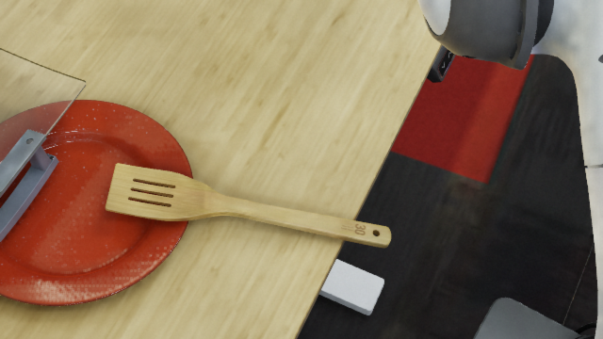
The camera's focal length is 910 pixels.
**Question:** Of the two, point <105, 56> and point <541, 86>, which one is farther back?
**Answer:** point <541, 86>

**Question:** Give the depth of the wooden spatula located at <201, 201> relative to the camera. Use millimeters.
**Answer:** 951 millimetres

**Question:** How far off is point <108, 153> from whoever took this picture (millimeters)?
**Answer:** 1017 millimetres

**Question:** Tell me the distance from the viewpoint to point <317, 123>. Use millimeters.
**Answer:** 1058 millimetres

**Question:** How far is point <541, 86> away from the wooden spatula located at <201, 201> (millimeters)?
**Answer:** 1386 millimetres

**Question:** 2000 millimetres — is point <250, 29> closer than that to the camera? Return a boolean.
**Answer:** true

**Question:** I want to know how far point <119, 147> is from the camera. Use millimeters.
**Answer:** 1018 millimetres

